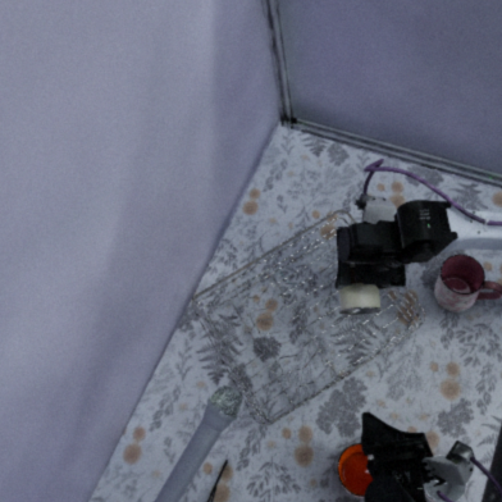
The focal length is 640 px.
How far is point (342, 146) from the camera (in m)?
1.64
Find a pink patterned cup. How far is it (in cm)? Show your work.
Pixel: (462, 270)
Edges: (456, 254), (473, 303)
Apparent span = sqrt((473 - 456)**2 + (303 - 254)**2) = 52 px
True span ~ 10.6 cm
Depth = focal length * true span / apparent span = 640 * 10.6 / 52 = 130.5 cm
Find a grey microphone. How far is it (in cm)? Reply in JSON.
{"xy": [220, 404], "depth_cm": 93.5}
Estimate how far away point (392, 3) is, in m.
1.26
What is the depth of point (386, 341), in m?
1.38
